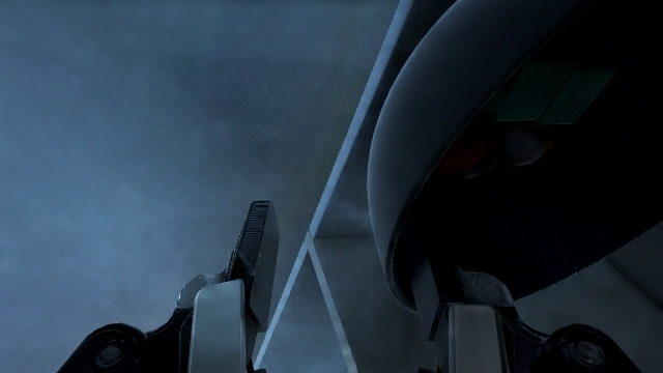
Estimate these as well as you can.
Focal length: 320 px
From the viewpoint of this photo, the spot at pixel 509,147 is 0.162 m away.
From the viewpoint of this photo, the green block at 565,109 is 0.138 m away.
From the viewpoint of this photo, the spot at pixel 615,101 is 0.164 m away.
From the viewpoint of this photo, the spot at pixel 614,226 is 0.172 m away.
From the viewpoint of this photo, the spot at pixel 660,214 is 0.161 m away.
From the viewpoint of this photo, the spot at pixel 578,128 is 0.178 m away.
